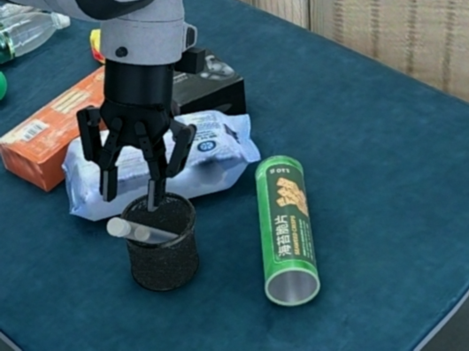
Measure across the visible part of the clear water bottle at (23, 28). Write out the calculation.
Actual size ≈ 6.0 cm
Opposite edges: (18, 15), (33, 49)
Size in the image = sqrt((33 - 18)^2 + (49 - 15)^2) = 37 px
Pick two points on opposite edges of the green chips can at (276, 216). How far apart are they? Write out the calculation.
Actual size ≈ 6.2 cm
Opposite edges: (259, 218), (308, 213)
Size in the image = sqrt((308 - 259)^2 + (218 - 213)^2) = 49 px
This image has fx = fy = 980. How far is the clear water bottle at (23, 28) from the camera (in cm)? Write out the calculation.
Depth = focal length * actual size / size in the image = 980 * 6.0 / 37 = 158.9 cm
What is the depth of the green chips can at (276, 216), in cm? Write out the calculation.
Depth = focal length * actual size / size in the image = 980 * 6.2 / 49 = 124.0 cm
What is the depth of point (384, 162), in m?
1.366
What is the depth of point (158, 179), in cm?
106.8
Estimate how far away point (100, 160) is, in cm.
108.5
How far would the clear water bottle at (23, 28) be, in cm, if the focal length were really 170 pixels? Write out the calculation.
Depth = focal length * actual size / size in the image = 170 * 6.0 / 37 = 27.6 cm
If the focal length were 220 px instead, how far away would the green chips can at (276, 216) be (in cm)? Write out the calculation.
Depth = focal length * actual size / size in the image = 220 * 6.2 / 49 = 27.8 cm
